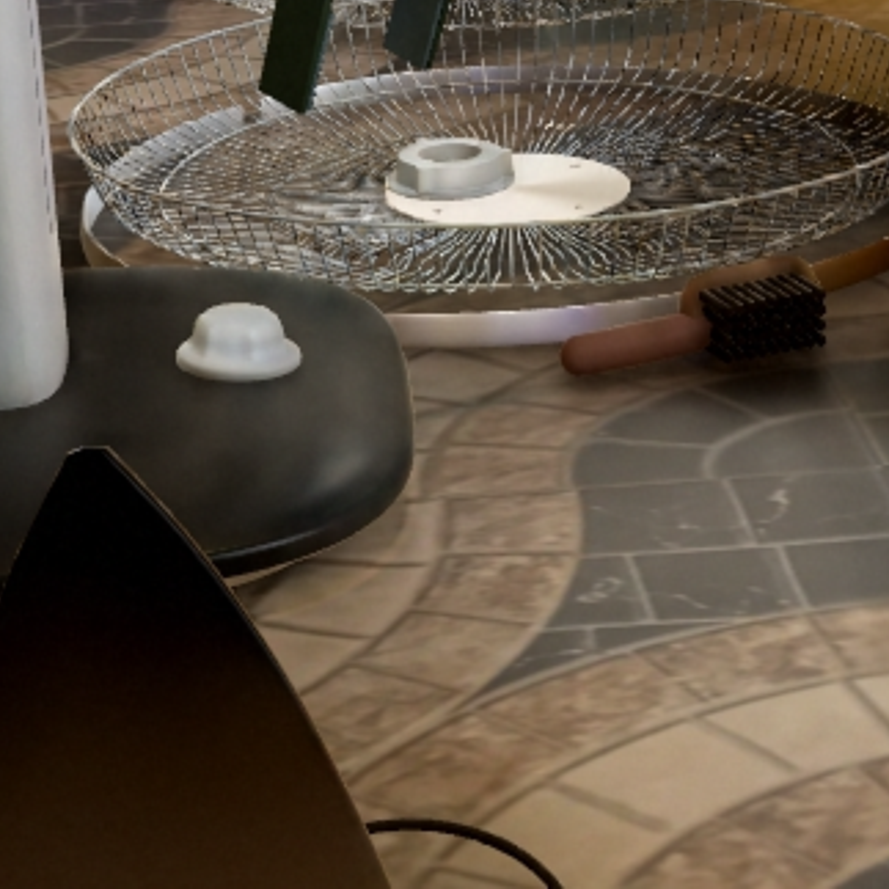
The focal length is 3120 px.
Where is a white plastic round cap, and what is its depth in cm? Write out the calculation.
Location: (257, 342)
Endpoints: (184, 342), (293, 342)
Apparent size = 293 − 184 = 109 px
True size ≈ 4.4 cm
Depth = focal length × true size ÷ apparent size = 3120 × 4.4 ÷ 109 = 125.9 cm
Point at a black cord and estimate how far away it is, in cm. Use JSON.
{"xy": [549, 882], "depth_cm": 90.4}
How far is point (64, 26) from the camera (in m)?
1.966
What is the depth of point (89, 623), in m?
0.617
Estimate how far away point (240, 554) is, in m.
1.108
